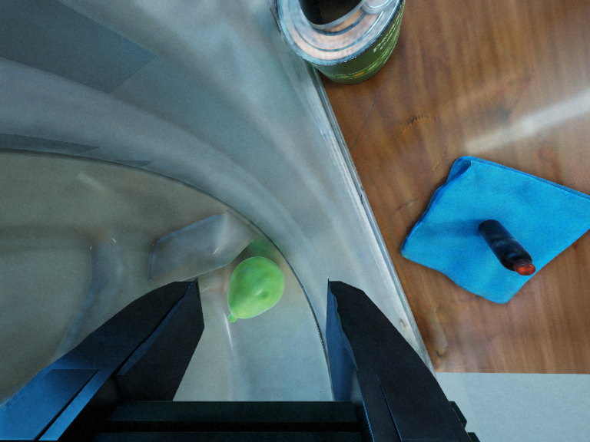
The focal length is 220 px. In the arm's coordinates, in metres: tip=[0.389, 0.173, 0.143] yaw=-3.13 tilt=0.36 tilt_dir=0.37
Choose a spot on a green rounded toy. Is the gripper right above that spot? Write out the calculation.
Green rounded toy: pixel (258, 295)
Going straight down, the gripper lands at: (313, 228)
Error right in the image ≈ -0.019 m
Error up in the image ≈ -0.026 m
Image right, in the arm's axes = (cos(yaw), sin(yaw)) = (cos(-3.13), sin(-3.13)) = (-1.000, -0.012)
Image up, in the arm's axes = (-sin(yaw), cos(yaw)) = (0.012, -1.000)
Move = error right × image right + error up × image up = -0.019 × (-1.000, -0.012) + (-0.026) × (0.012, -1.000) = (0.019, 0.026) m
New position = tip + move = (0.389, 0.173) + (0.019, 0.026) = (0.408, 0.199) m
Length of the move = √(0.019² + 0.026²) = 0.032 m
Lined up (within 0.02 m)? 0.032 ≥ 0.02, so no
